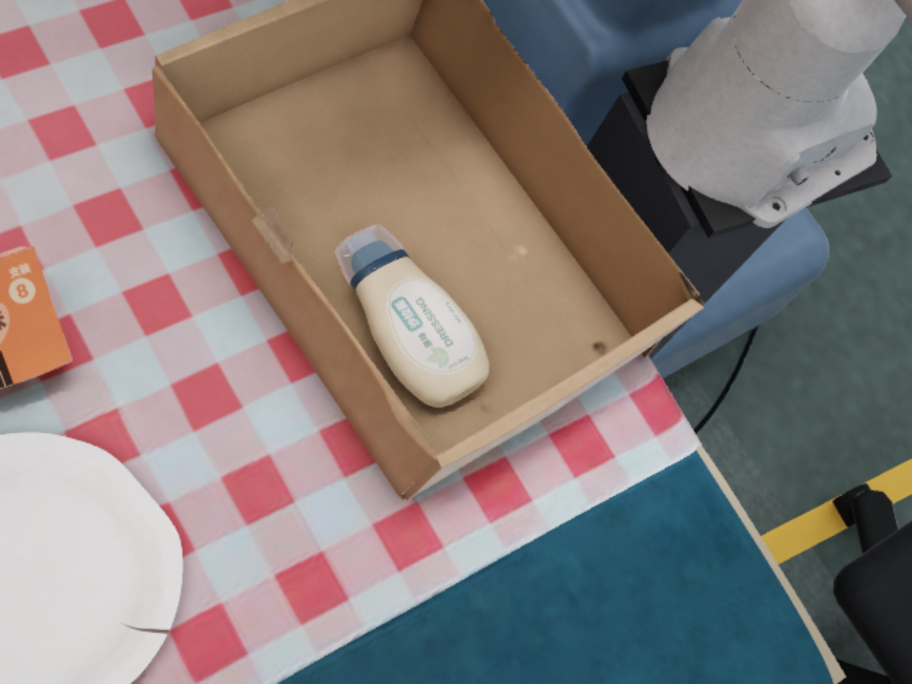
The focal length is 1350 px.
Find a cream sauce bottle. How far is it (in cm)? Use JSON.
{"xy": [451, 358], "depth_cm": 100.9}
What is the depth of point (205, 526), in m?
0.952
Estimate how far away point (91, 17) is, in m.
1.099
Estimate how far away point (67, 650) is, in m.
0.894
